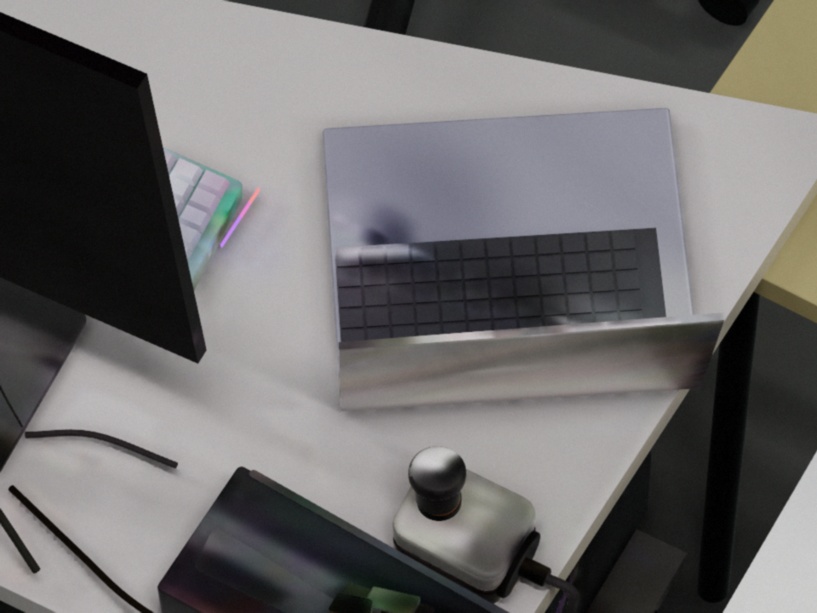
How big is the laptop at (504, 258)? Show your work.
Real span ≈ 25.1 cm
Edges: (331, 269), (685, 247)
Span in the image = √((685 - 331)² + (269 - 247)²) = 355 px
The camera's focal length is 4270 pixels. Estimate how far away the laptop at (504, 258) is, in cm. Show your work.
Distance = focal length × real span / span in the image = 4270 × 25.1 / 355 = 301.9 cm
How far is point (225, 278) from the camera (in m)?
3.033
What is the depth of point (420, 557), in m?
2.890
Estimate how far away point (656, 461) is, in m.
3.793
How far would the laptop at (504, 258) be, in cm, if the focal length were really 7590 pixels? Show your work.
Distance = focal length × real span / span in the image = 7590 × 25.1 / 355 = 536.6 cm
